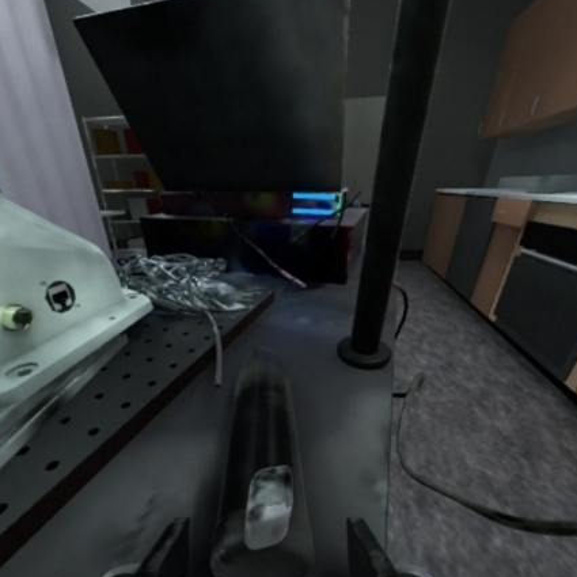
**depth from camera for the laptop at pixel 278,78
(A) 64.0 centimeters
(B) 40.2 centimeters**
B

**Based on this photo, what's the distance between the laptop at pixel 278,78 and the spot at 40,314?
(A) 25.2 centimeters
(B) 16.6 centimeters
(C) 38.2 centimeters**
C

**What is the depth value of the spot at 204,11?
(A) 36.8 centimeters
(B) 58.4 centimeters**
A

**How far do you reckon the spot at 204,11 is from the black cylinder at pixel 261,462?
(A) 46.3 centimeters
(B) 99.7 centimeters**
A

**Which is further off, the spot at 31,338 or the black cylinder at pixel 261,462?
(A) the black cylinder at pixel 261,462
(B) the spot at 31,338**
B

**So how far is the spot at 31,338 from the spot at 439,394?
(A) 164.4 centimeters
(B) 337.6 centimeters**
A

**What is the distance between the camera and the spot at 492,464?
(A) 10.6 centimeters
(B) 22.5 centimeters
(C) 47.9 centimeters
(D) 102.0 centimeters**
D

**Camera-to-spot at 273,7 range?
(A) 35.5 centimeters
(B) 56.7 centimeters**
A

